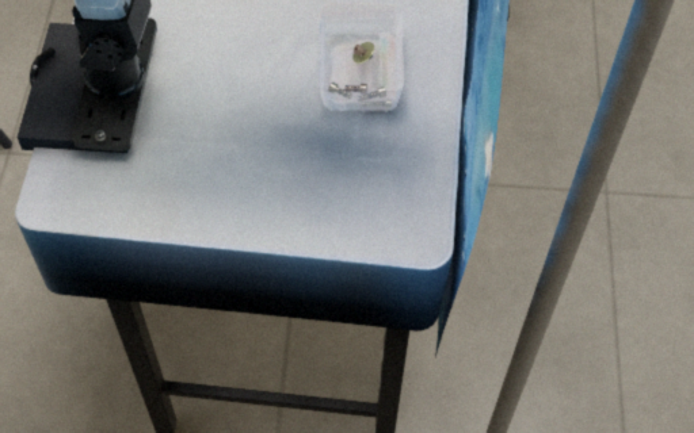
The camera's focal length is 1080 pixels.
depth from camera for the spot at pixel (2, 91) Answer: about 2.26 meters
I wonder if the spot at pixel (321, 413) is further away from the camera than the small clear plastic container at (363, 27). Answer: yes
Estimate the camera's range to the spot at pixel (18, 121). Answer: about 2.22 meters
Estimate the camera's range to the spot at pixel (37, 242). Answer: about 1.25 meters
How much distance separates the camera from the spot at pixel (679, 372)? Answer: about 1.94 meters
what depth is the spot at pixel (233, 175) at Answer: about 1.26 meters
